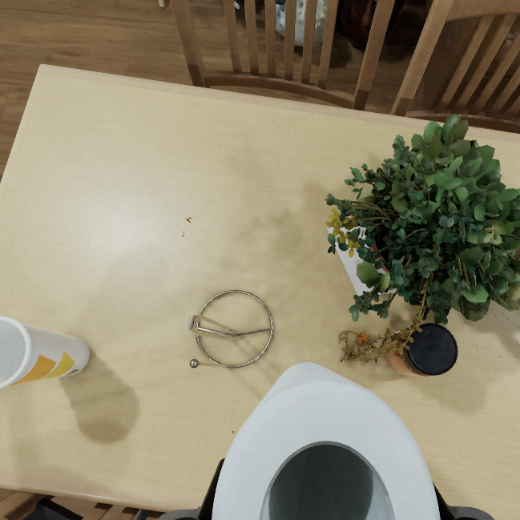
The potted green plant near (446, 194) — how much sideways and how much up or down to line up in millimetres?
Shift it 189 mm to the right and 177 mm up.
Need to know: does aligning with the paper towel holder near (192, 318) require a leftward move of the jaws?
yes
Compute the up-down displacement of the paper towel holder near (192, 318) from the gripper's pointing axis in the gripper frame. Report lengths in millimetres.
About 30 mm up.
